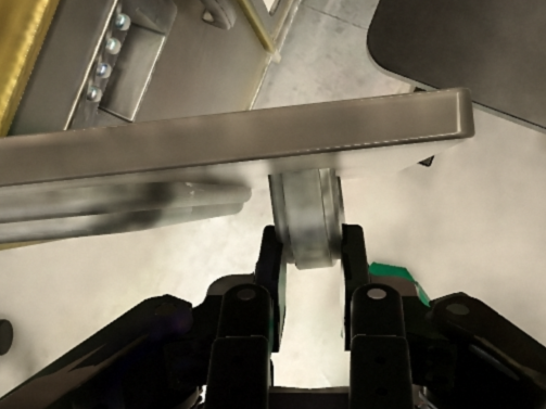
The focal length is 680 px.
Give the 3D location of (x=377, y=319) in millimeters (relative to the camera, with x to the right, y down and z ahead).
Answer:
(24, 26, 151)

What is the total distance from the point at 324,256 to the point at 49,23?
0.265 metres

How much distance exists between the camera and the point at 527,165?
107.3 cm

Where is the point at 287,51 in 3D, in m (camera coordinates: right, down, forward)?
(0.024, -0.252, 1.112)

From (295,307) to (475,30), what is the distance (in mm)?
780

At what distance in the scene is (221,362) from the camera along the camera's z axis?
0.441 ft

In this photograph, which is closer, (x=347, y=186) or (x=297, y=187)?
(x=297, y=187)

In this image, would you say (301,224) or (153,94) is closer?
(301,224)

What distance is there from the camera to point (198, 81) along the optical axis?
2.436 ft

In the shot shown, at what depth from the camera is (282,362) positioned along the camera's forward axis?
1122mm

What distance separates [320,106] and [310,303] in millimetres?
1015

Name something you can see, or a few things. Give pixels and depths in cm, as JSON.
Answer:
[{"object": "door", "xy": [189, 182], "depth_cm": 19.0}]

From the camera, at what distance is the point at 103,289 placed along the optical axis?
1153mm

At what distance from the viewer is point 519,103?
15.40 inches

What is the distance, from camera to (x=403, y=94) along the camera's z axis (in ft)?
0.383

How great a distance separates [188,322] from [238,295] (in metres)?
0.013

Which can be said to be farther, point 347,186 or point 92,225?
point 347,186

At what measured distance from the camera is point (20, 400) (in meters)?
0.133
